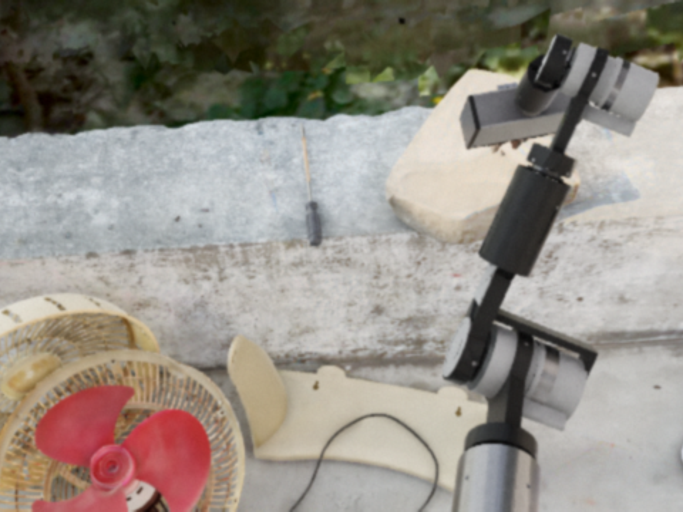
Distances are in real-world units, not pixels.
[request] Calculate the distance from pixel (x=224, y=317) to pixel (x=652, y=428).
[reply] approx 0.74 m
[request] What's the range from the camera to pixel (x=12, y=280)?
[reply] Roughly 1.46 m.
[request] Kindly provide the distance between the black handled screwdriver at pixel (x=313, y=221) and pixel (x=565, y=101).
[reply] roughly 0.42 m
